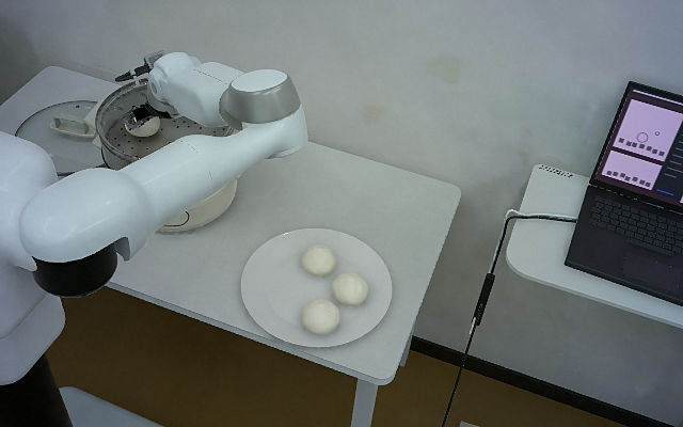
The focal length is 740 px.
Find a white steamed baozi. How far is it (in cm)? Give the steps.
Position in the image: (323, 313)
Endpoints: (302, 317), (339, 317)
Size in the image = 339 - 302 = 37 px
Physical size ≈ 7.3 cm
Depth = focal length * physical size / size in the image = 740 * 7.3 / 37 = 146.0 cm
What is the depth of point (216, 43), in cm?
183.4
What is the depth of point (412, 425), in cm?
217.9
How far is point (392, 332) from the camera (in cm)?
150.6
